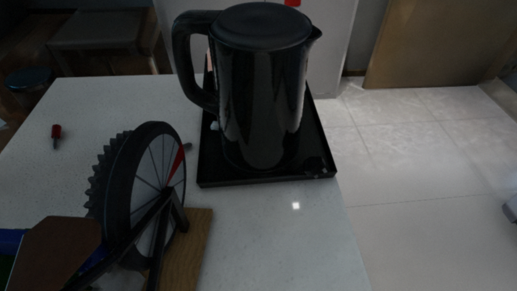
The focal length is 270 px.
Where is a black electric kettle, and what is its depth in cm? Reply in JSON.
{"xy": [261, 75], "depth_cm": 33.4}
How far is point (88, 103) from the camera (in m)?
0.604
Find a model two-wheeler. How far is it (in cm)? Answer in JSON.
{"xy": [144, 169], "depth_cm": 28.7}
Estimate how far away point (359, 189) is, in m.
1.515
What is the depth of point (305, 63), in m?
0.367
